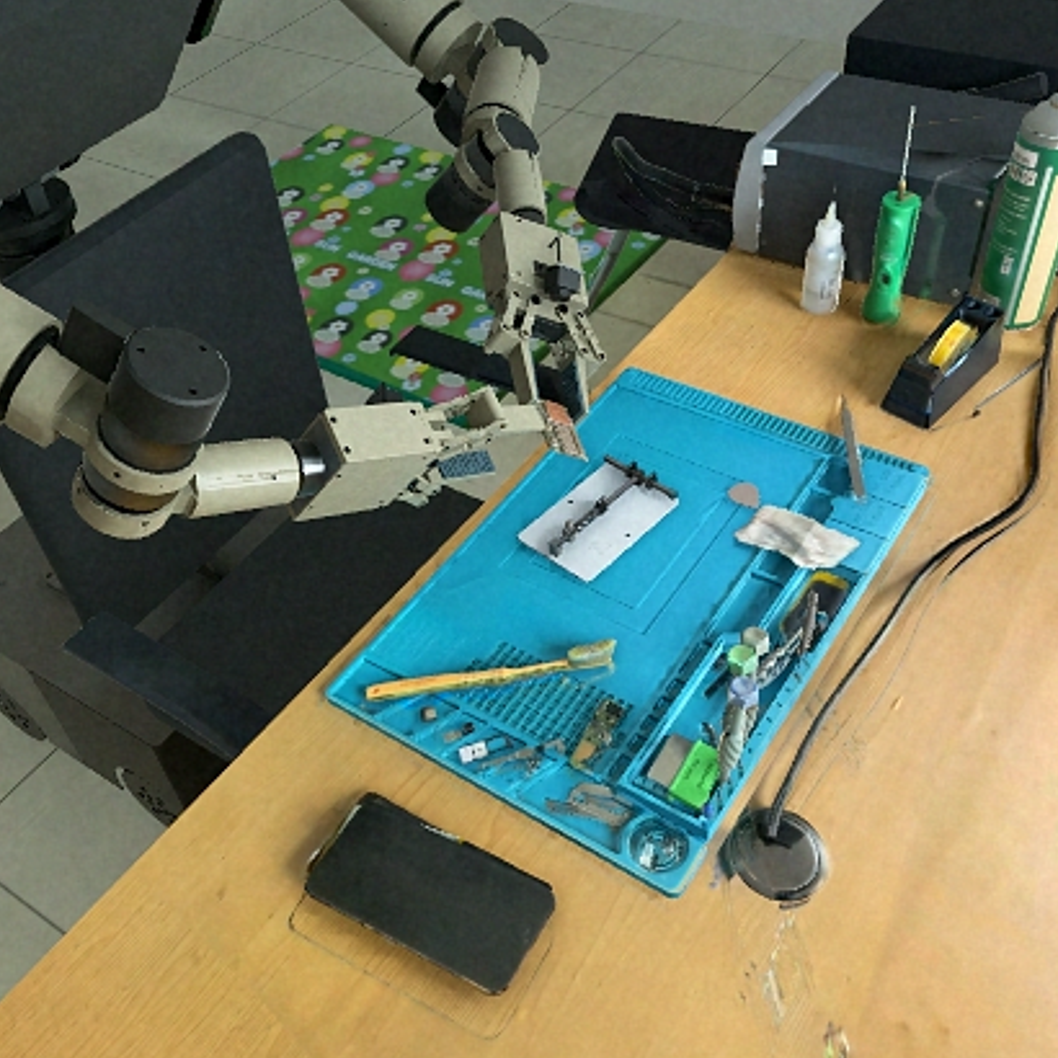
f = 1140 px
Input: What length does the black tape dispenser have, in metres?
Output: 0.140 metres
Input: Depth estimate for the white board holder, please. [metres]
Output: 0.951 metres
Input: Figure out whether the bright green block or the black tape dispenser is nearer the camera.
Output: the bright green block
